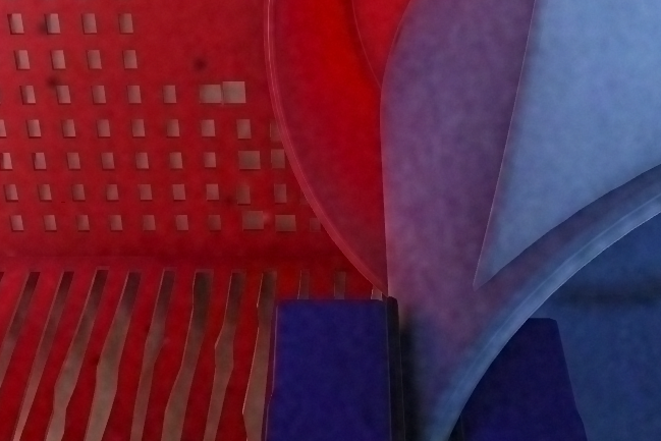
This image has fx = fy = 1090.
<question>Moving forward 30 centimetres along where it's aimed, does the hand stay short of the red basket at pixel <202, 41>?</question>
<answer>no</answer>
<question>lateral delta fingertips to the red basket at pixel <202, 41>
Tell me briefly.</question>
<answer>3.6 centimetres left.</answer>
